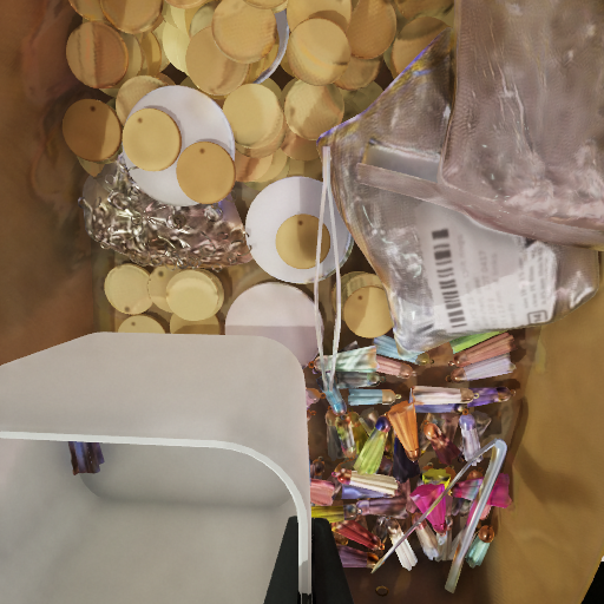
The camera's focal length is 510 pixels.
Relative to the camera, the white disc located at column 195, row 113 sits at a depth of 22.2cm.
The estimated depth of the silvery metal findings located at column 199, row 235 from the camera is 24.1cm.
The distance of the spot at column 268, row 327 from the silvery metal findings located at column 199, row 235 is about 5.9cm.
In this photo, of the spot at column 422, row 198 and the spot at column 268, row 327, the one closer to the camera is the spot at column 422, row 198.
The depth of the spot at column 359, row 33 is 21.3cm.
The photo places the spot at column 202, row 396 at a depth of 10.4cm.
